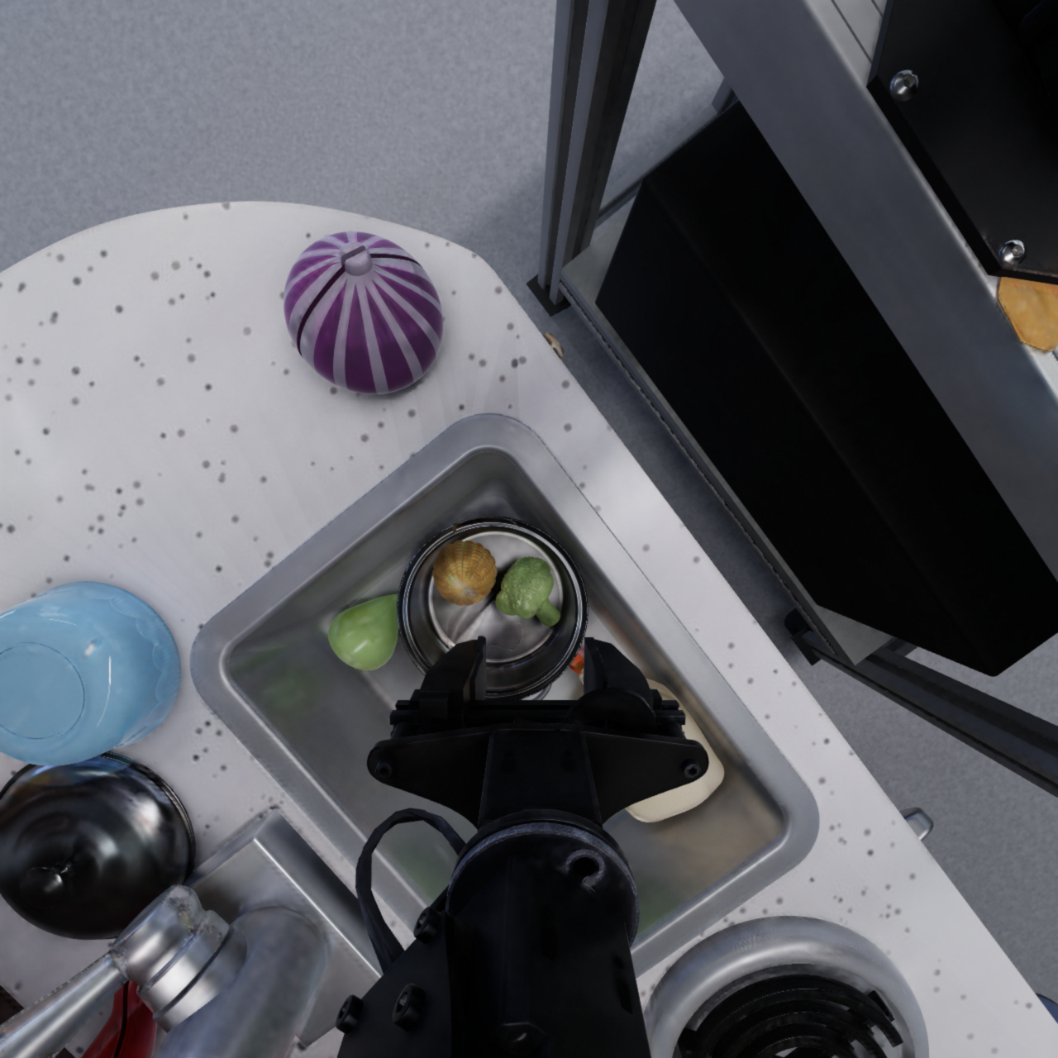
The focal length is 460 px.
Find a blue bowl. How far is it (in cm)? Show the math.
Pixel: (60, 698)
Endpoints: (90, 581), (90, 758)
Size in the image = 758 - 581 = 177 px
Actual size ≈ 7.2 cm
Distance from the camera = focal length * actual size / size in the image = 460 * 7.2 / 177 = 18.7 cm
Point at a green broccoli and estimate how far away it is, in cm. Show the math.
Pixel: (524, 588)
Endpoints: (525, 618), (542, 559)
Size in the image = sqrt((542 - 525)^2 + (618 - 559)^2) = 61 px
Actual size ≈ 3.4 cm
Distance from the camera = focal length * actual size / size in the image = 460 * 3.4 / 61 = 25.6 cm
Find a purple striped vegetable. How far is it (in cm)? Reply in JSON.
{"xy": [359, 303], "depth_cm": 14.4}
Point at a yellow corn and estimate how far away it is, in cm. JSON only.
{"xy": [457, 569], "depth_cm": 22.9}
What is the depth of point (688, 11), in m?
0.183
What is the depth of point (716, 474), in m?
0.551
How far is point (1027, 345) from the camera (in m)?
0.160
